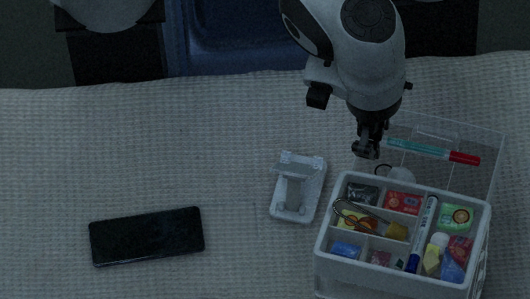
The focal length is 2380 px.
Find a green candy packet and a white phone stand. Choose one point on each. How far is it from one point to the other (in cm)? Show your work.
Green candy packet: at (447, 218), depth ≈ 325.4 cm
White phone stand: at (294, 176), depth ≈ 339.4 cm
Gap in the image plane ≈ 21.8 cm
Depth gap = 339.4 - 325.4 = 14.0 cm
Straight-line distance = sqrt(gap in the image plane^2 + depth gap^2) = sqrt(21.8^2 + 14.0^2) = 25.9 cm
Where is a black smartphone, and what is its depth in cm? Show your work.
Pixel: (172, 240)
Opposite edges: (90, 245), (202, 228)
Size in the image = sqrt((202 - 90)^2 + (245 - 228)^2) = 113 px
Physical size ≈ 16.5 cm
Depth = focal length * physical size / size in the image = 2380 * 16.5 / 113 = 347.5 cm
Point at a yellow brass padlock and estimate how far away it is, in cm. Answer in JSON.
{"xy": [399, 231], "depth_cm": 324.7}
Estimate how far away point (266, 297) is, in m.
3.428
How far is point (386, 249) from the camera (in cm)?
324.2
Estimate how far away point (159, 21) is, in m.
3.667
